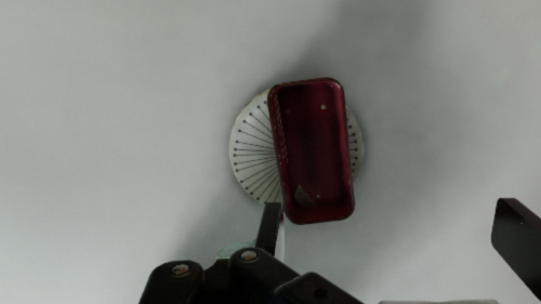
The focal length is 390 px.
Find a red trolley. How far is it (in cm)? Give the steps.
Position in the image: (317, 164)
Edge pixels: (303, 80), (321, 222)
Size in pixels = √((321 - 303)² + (222 - 80)²) = 143 px
Actual size ≈ 9.8 cm
Distance from the camera = focal length × actual size / size in pixels = 390 × 9.8 / 143 = 26.7 cm
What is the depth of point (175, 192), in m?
0.321
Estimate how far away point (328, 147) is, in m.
0.275
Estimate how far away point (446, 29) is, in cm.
28.3
